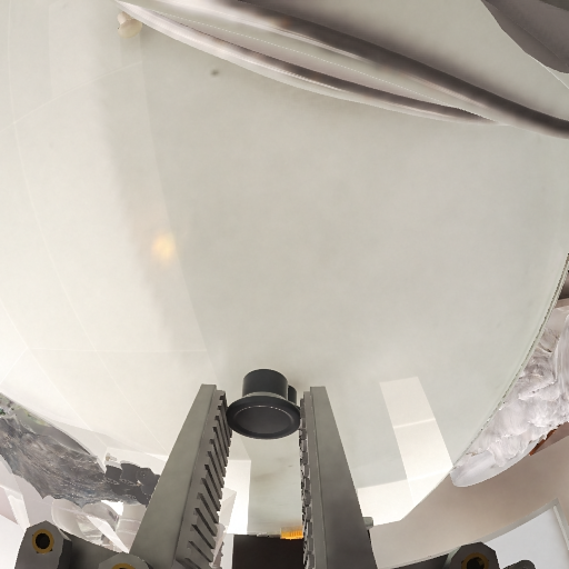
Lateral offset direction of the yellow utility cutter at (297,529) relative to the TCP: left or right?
right
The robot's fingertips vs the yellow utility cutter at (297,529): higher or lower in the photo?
higher
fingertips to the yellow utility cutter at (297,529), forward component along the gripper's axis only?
0.079 metres
